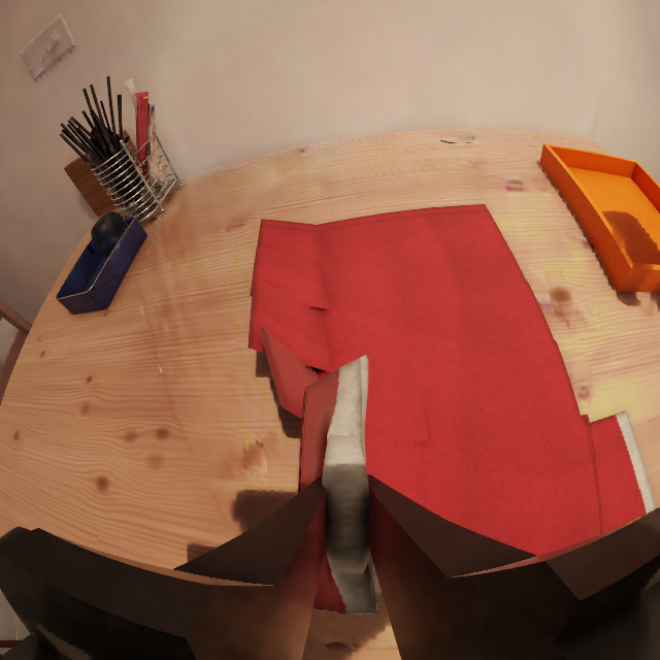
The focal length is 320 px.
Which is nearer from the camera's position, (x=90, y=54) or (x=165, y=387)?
(x=165, y=387)

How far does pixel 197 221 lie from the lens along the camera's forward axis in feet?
1.55

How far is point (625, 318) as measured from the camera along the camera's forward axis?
0.788 feet

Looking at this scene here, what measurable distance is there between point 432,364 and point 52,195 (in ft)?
3.21

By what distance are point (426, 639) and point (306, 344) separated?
0.24 meters

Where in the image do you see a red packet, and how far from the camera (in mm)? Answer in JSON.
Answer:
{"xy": [140, 105], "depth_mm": 394}

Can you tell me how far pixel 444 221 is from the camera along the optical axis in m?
0.35

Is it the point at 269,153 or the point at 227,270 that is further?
the point at 269,153

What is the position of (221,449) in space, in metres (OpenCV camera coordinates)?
(-0.095, 0.104, 0.258)

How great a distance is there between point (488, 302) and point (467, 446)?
13.8 centimetres

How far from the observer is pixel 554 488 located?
0.18m

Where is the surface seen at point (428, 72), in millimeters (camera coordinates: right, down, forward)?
(178, -465, 435)

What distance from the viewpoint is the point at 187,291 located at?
14.96 inches

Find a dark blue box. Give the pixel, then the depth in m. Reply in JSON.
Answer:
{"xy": [90, 291], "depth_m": 0.368}

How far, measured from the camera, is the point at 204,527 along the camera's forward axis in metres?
0.22

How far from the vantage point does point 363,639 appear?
15.3 centimetres

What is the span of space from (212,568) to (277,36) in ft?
2.10

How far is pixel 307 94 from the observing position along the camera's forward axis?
0.48 m

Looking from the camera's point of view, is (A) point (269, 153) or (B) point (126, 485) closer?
(B) point (126, 485)

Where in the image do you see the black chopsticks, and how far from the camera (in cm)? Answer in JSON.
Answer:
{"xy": [99, 124], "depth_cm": 34.8}

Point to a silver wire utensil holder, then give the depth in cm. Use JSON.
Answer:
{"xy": [149, 196], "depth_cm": 49.3}
